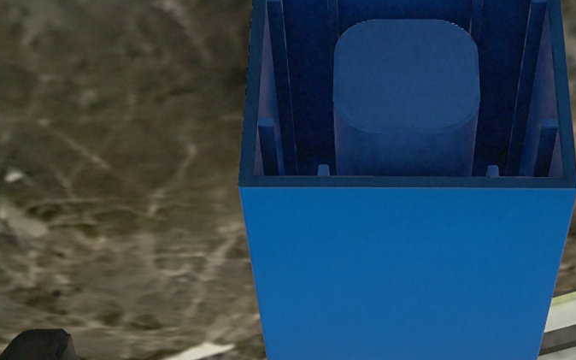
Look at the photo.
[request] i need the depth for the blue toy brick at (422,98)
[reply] around 127 mm
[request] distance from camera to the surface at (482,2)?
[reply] around 139 mm
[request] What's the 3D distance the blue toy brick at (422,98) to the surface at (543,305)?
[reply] around 27 mm
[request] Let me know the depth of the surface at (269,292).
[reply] around 136 mm
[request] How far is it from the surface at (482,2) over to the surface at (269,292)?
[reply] around 39 mm
